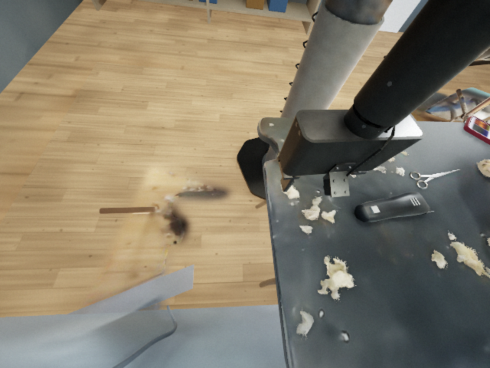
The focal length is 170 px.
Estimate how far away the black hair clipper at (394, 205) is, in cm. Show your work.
Real size ≈ 16.2 cm
Edge pixels: (354, 212), (426, 201)
Apparent size = sqrt((426 - 354)^2 + (212 - 201)^2) = 73 px
Distance from the camera = focal length * real size / apparent size = 170 * 16.2 / 73 = 37.7 cm
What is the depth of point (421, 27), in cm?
10.9
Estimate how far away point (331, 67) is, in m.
0.529
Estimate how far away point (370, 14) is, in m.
0.424
